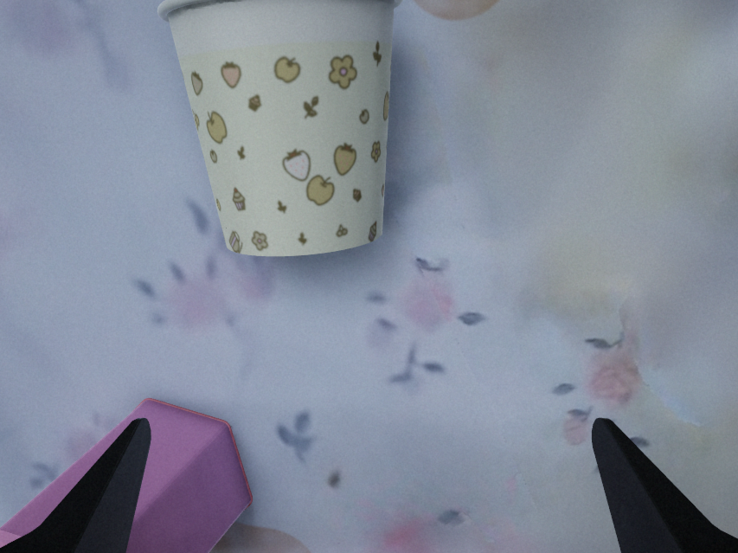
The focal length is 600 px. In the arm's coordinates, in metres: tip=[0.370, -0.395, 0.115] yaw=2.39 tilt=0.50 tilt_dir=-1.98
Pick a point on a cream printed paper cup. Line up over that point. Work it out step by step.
Cream printed paper cup: pixel (274, 79)
Spot straight below the gripper: (415, 306)
Gap right in the picture: about -0.034 m
Gap up in the picture: about 0.070 m
Picture right, in the arm's axes = (cos(yaw), sin(yaw)) = (cos(2.39), sin(2.39)) = (-0.731, 0.683)
Picture up, in the arm's axes = (-sin(yaw), cos(yaw)) = (-0.683, -0.731)
Move = gap right * picture right + gap up * picture up = -0.034 * (-0.731, 0.683) + 0.070 * (-0.683, -0.731) = (-0.023, -0.074) m
New position = tip + move = (0.370, -0.395) + (-0.023, -0.074) = (0.347, -0.469) m
Length of the move = sqrt((-0.023)^2 + (-0.074)^2) = 0.077 m
Already lined up (within 0.02 m)? 0.077 >= 0.02, so no
